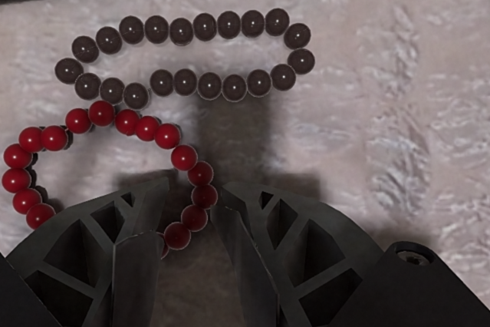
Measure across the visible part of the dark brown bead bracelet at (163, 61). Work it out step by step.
Physical span: about 9.4 cm
Opposite edges: (54, 67), (312, 53)
Span in pixels = sqrt((312 - 54)^2 + (67 - 53)^2) = 258 px
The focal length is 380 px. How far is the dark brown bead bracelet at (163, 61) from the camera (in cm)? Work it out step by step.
Distance from the camera = focal length * physical span / span in pixels = 380 * 9.4 / 258 = 13.8 cm
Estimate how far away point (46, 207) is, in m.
0.13
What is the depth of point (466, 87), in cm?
14.9
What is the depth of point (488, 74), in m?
0.15
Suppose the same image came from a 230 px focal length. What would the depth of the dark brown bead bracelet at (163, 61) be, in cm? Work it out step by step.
Distance from the camera = focal length * physical span / span in pixels = 230 * 9.4 / 258 = 8.4 cm
